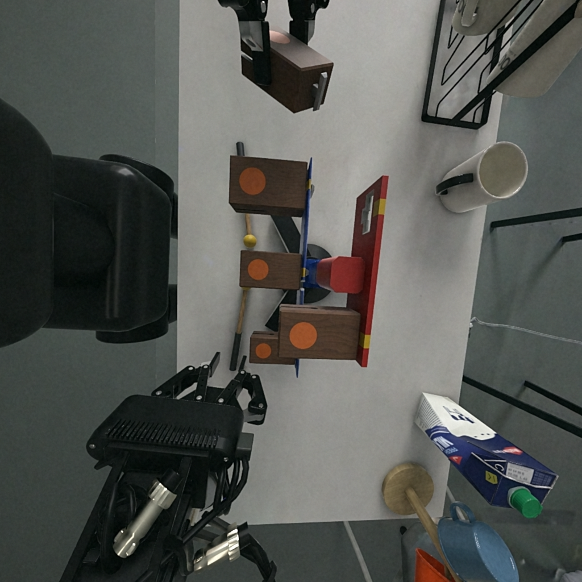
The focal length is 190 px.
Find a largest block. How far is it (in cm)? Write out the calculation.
Position in the image: (277, 191)
Edges: (229, 183), (306, 189)
Apparent size = √((306 − 229)² + (189 − 183)²) = 77 px
Real size ≈ 9.2 cm
Depth = focal length × real size / apparent size = 190 × 9.2 / 77 = 22.7 cm
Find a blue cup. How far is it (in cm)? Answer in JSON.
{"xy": [491, 561], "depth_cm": 25.8}
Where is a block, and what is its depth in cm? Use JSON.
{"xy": [301, 88], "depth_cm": 18.0}
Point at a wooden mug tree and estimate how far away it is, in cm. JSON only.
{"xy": [408, 480], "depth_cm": 41.1}
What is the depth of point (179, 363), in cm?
36.5
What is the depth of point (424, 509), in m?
0.373
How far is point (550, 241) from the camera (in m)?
1.215
